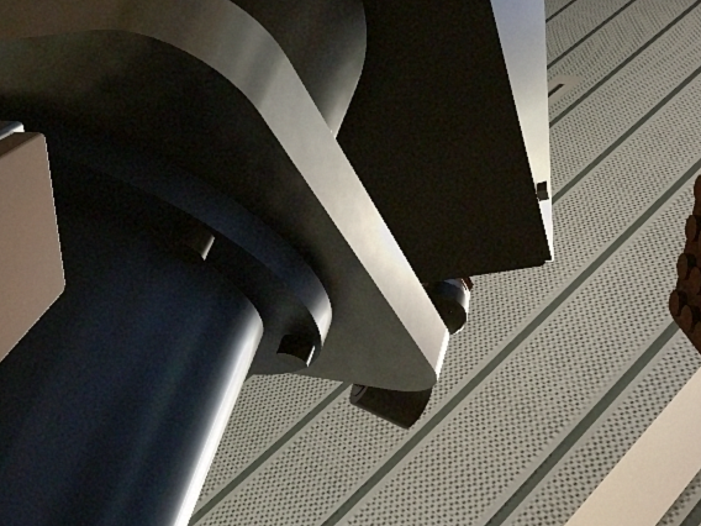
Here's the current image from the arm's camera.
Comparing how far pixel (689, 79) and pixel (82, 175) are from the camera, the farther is pixel (689, 79).
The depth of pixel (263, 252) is 0.180m.
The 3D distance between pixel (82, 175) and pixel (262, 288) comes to 0.052m.
